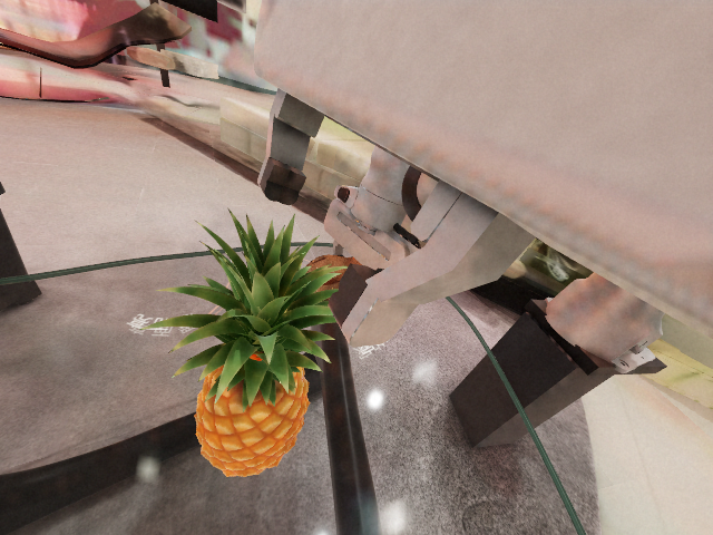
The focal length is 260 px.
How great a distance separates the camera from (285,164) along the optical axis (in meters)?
0.131

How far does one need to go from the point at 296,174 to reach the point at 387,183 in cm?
26.0

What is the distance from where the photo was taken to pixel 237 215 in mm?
1317

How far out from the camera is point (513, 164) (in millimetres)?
33

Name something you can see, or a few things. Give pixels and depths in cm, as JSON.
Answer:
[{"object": "pineapple", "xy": [237, 400], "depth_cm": 17.3}]

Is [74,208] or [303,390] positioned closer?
[303,390]

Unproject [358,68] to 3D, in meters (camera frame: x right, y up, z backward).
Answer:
(0.000, 0.047, -0.061)

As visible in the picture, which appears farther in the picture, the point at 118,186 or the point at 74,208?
the point at 118,186

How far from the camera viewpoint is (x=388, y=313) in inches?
2.63

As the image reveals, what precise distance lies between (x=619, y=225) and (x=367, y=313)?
4.6cm

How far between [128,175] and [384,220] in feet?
5.383

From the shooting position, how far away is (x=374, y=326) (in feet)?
0.221

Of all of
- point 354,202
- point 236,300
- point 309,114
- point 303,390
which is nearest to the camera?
point 309,114

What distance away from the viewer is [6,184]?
105.3 centimetres

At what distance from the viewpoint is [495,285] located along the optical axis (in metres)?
1.246

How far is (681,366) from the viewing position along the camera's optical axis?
1028 millimetres

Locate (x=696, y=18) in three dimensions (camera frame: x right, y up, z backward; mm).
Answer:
(30, 22, -23)
